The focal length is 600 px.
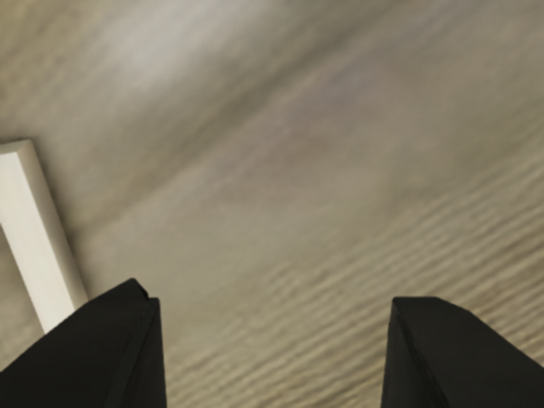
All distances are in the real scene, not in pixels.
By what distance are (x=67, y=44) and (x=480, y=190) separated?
0.11 metres

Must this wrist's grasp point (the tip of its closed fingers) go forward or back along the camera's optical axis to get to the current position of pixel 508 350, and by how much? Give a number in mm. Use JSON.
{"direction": "back", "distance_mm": 20}

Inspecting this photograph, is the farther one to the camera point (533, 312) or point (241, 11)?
point (533, 312)

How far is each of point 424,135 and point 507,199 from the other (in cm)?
2.9

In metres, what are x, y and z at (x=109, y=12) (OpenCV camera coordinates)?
(-0.037, -0.044, 0.137)

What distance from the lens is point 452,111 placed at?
14.8cm

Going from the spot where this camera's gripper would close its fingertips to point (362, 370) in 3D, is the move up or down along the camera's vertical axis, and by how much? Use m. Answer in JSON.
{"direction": "down", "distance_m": 0.026}

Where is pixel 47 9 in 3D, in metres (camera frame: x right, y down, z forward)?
(-0.051, -0.044, 0.136)

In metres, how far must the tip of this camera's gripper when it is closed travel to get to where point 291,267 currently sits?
0.07

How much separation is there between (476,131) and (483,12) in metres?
0.03

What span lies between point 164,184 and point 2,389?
3.70 inches

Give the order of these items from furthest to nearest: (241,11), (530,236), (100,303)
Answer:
(530,236) > (241,11) > (100,303)

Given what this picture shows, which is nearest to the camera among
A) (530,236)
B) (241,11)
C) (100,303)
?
(100,303)

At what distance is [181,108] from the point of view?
0.479ft

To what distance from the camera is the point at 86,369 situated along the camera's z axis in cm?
6.7

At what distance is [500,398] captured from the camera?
2.45 inches

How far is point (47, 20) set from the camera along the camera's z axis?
0.14 meters

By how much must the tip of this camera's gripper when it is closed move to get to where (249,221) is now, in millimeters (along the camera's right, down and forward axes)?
(-7, -19, 64)

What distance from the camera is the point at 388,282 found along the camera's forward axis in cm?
16.6

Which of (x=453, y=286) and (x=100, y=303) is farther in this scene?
(x=453, y=286)

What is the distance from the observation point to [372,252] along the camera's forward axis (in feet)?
0.53

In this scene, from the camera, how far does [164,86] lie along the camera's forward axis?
144 millimetres

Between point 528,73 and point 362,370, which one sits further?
point 362,370

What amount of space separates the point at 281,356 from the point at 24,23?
0.363 ft

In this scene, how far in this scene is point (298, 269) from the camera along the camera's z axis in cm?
16.4

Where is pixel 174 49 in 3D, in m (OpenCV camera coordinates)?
(-0.023, -0.036, 0.140)

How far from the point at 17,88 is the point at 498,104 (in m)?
0.12
